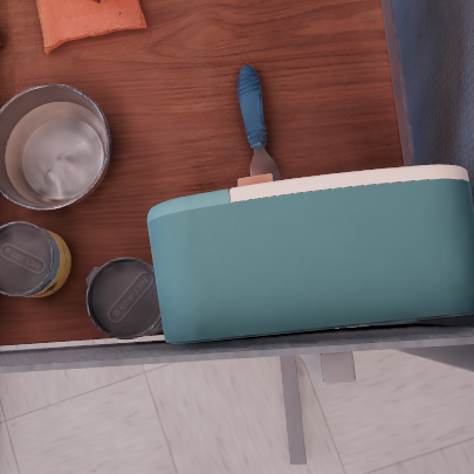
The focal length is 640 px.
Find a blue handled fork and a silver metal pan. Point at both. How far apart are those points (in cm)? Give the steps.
Blue handled fork: pixel (259, 137), depth ≈ 59.1 cm
Silver metal pan: pixel (70, 160), depth ≈ 62.7 cm
Gap in the image plane ≈ 18.1 cm
Depth gap = 62.7 − 59.1 = 3.6 cm
Total distance = √(gap in the image plane² + depth gap²) = √(18.1² + 3.6²) = 18.5 cm
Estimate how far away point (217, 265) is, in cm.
43.8
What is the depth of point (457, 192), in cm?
43.0
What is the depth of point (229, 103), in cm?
61.7
